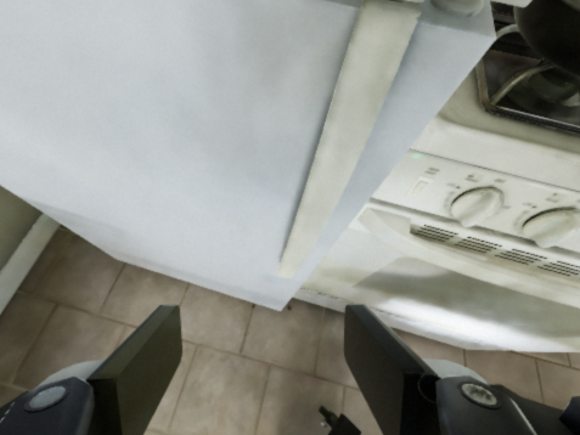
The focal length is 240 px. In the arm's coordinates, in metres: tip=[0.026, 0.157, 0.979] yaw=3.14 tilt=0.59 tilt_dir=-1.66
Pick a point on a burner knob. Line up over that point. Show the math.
Burner knob: at (540, 231)
Spot straight below the gripper: (252, 344)
Error right in the picture ≈ 0.346 m
Error up in the picture ≈ 0.120 m
Picture right, in the arm's axes = (cos(yaw), sin(yaw)) = (cos(3.14), sin(3.14)) = (-1.000, 0.002)
Picture up, in the arm's axes = (-sin(yaw), cos(yaw)) = (-0.002, -1.000)
Move = error right × picture right + error up × picture up = 0.346 × (-1.000, 0.002) + 0.120 × (-0.002, -1.000) = (-0.346, -0.119) m
Goal = tip + move = (0.026, 0.157) + (-0.346, -0.119) = (-0.320, 0.038) m
Distance to move = √((-0.346)² + (-0.119)²) = 0.366 m
Lined up already (within 0.02 m)? 0.366 ≥ 0.02, so no
